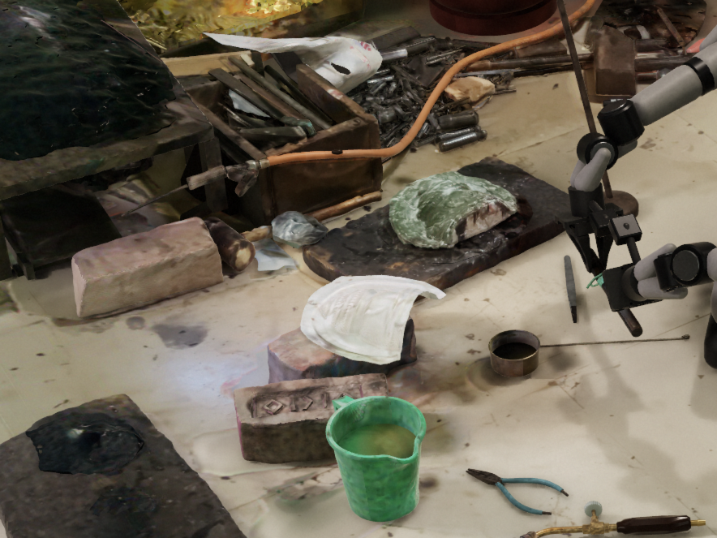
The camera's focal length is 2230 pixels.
For a 0.31 metres opening, is the brick at pixel (179, 263) narrow enough? (Y/N)
Y.
Longest side of the brick at pixel (179, 263) — how long?
Around 0.25 metres.
distance from camera to the brown rectangular block at pixel (613, 49)?
Around 4.38 metres.
